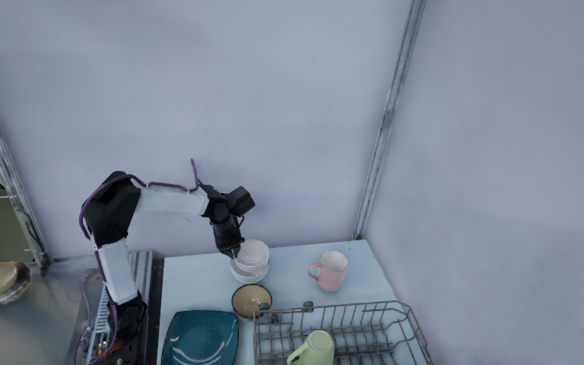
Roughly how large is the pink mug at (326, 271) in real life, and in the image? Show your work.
Physical size: about 11.7 cm
Opposite edges: (317, 282), (343, 254)
Size in the image = sqrt((343 - 317)^2 + (282 - 254)^2) = 38 px
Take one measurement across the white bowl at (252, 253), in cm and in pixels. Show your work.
Physical size: about 11.2 cm
Opposite edges: (239, 267), (264, 242)
Size in the image = sqrt((264 - 239)^2 + (267 - 242)^2) = 35 px
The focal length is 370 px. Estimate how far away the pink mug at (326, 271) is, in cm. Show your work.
Depth = focal length * physical size / size in the image = 370 * 11.7 / 38 = 113.9 cm
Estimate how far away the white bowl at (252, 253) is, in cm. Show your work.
Depth = focal length * physical size / size in the image = 370 * 11.2 / 35 = 118.4 cm
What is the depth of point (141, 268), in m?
1.168
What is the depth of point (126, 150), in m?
1.011
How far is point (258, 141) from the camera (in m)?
1.087
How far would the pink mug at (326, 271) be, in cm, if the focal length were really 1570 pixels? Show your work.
Depth = focal length * physical size / size in the image = 1570 * 11.7 / 38 = 483.4 cm
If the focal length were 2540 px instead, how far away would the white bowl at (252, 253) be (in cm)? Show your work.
Depth = focal length * physical size / size in the image = 2540 * 11.2 / 35 = 812.8 cm
